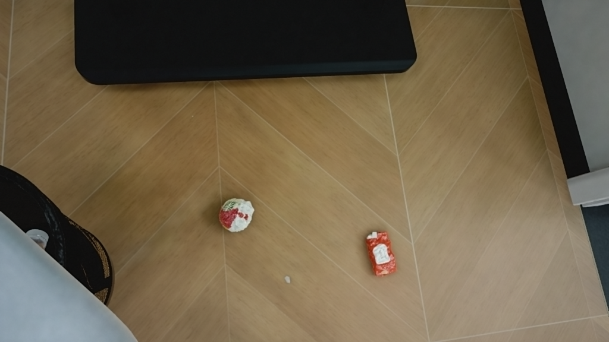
How far does the red snack wrapper seen at (x=385, y=263) lie from the point of view of this shot? [centimeters] Return JSON. Answer: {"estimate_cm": 84.9}
distance camera the spot at (x=428, y=102)
[centimeters] Return JSON. Answer: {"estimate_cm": 100.1}
Depth check: is the spot at (x=574, y=0) in front of the spot at (x=57, y=94) from the camera's point of view? Return JSON. Answer: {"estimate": false}
Kindly provide the distance between the spot at (x=600, y=45) and the red snack wrapper seen at (x=385, y=263). [centimeters] Return JSON. Answer: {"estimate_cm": 68.7}
The spot at (x=600, y=45) and the spot at (x=476, y=17): how much farther off is the second one? [centimeters] Return JSON. Answer: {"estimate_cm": 17.3}
